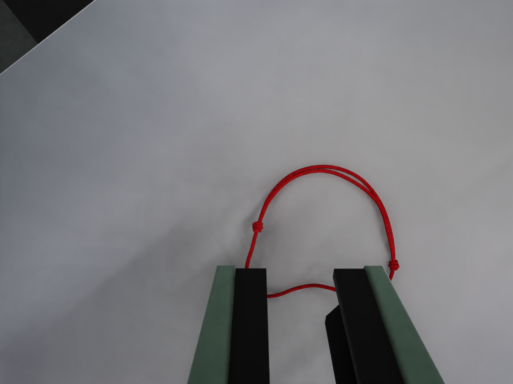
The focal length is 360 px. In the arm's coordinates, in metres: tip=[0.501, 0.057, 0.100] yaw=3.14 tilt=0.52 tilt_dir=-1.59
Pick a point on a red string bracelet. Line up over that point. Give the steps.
Red string bracelet: at (393, 263)
Spot straight below the gripper: (284, 260)
Error right in the image ≈ 0.040 m
Error up in the image ≈ 0.000 m
Image right, in the arm's axes = (cos(yaw), sin(yaw)) = (cos(3.14), sin(3.14)) = (-1.000, 0.002)
Image up, in the arm's axes = (-sin(yaw), cos(yaw)) = (-0.002, -1.000)
Move = error right × image right + error up × image up = 0.040 × (-1.000, 0.002) + 0.000 × (-0.002, -1.000) = (-0.040, 0.000) m
Target = tip + move = (0.501, 0.057) + (-0.040, 0.000) = (0.461, 0.057) m
Length of the move = √((-0.040)² + 0.000²) = 0.040 m
Lined up before moving (within 0.02 m)? 0.040 ≥ 0.02, so no
